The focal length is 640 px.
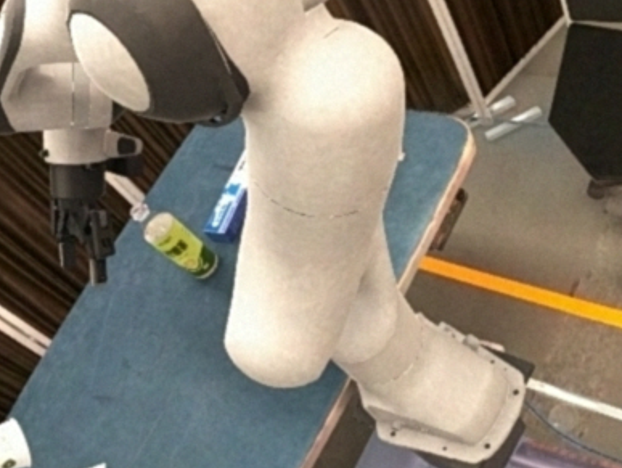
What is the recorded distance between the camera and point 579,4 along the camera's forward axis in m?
1.412

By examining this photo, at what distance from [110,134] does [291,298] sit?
15.74 inches

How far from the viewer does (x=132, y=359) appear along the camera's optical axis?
1.163 meters

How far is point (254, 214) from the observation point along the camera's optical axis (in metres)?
0.485

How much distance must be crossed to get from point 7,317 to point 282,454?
1.106 m

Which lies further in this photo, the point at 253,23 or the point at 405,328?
the point at 405,328

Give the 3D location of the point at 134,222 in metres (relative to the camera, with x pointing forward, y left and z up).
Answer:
(1.404, 0.400, 0.023)

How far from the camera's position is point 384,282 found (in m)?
0.661

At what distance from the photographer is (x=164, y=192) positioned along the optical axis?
4.636 feet

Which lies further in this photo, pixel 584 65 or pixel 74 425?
pixel 584 65

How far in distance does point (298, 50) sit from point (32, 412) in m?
1.140

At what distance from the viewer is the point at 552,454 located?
103.8 cm

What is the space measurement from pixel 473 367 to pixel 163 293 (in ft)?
2.229

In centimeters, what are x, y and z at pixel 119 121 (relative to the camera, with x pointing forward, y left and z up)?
(181.9, 57.3, 32.9)

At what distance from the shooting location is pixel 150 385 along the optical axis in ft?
3.628

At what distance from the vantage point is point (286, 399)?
0.958m
